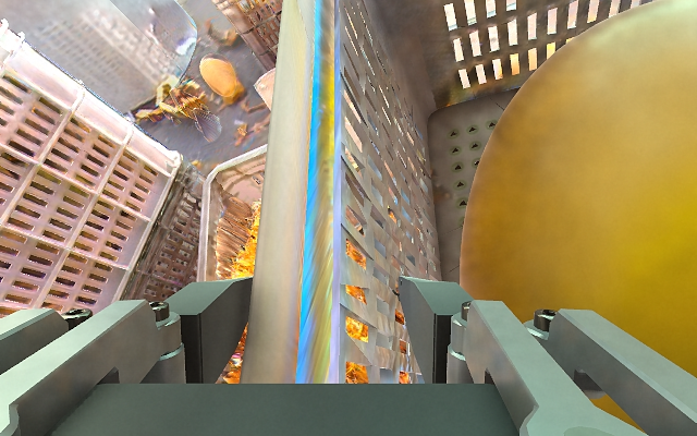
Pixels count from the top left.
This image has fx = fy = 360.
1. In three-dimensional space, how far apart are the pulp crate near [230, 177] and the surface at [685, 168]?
Around 599 mm
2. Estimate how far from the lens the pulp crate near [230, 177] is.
Around 626 mm
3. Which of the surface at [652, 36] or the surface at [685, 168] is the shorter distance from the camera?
The surface at [685, 168]
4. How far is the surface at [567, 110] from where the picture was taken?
Around 170 mm
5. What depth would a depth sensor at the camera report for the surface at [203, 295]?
Around 91 mm
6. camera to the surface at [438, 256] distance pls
Around 362 mm
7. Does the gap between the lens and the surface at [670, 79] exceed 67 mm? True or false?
True
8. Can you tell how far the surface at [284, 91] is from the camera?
Around 146 mm
